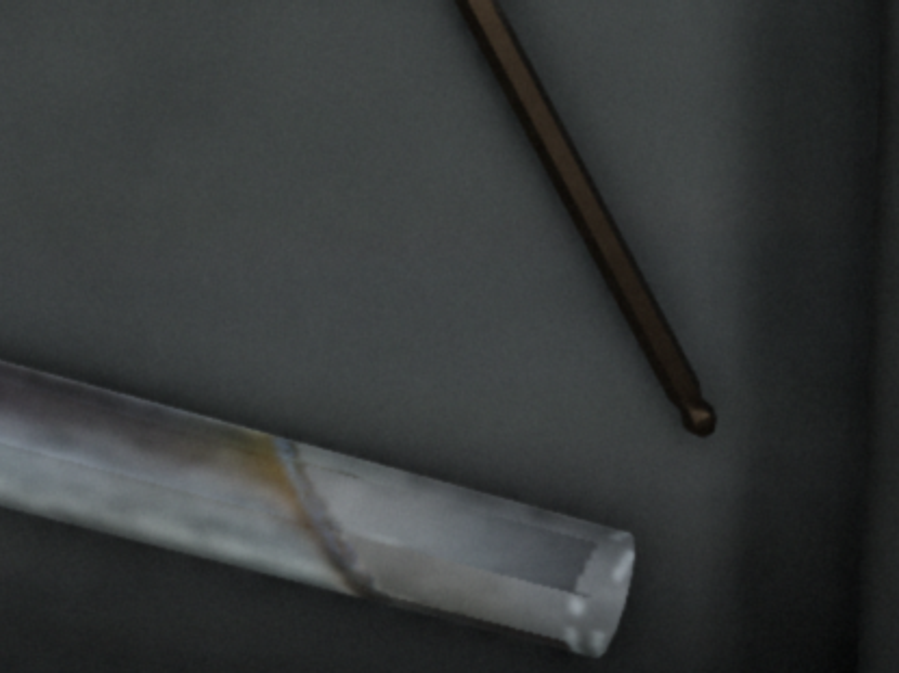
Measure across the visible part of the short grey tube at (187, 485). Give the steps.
True size ≈ 3.0 cm
Edge pixels: (172, 549), (205, 417)
Apparent size = sqrt((205 - 172)^2 + (549 - 417)^2) = 136 px
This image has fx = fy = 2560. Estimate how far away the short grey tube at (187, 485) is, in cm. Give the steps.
Distance = focal length * true size / apparent size = 2560 * 3.0 / 136 = 56.5 cm
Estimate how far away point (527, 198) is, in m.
0.576
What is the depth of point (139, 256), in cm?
56.7
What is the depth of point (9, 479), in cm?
55.1
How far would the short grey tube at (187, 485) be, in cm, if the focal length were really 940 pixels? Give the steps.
Distance = focal length * true size / apparent size = 940 * 3.0 / 136 = 20.7 cm
